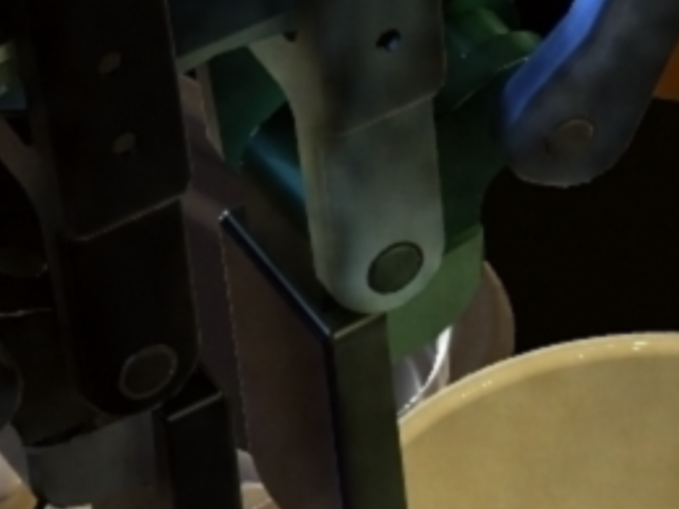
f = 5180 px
Of pixel [356, 471] and pixel [596, 191], the one sitting further away is pixel [596, 191].
Going straight from pixel [348, 314] to pixel [142, 139] covers 4.4 cm.
The estimated depth of pixel [69, 492] from the camera is 47.0 cm.
As far as I can tell, pixel [113, 379] is 45.7 cm from the camera.
The depth of pixel [408, 40] is 44.3 cm.
The 3D distance between pixel [596, 191] and pixel [113, 379] comes to 31.1 cm.
As the crow flies, pixel [356, 471] to pixel [408, 40] is 5.6 cm.
Looking through the camera, pixel [142, 139] is about 43.6 cm away.
